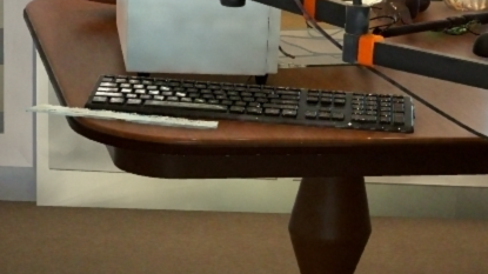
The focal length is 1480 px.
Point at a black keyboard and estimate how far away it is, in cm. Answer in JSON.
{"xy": [196, 100], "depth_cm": 205.0}
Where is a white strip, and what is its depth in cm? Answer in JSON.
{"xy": [74, 113], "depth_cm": 198.0}
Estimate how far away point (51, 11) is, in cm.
263.3
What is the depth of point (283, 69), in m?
2.337
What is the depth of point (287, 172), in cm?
210.6
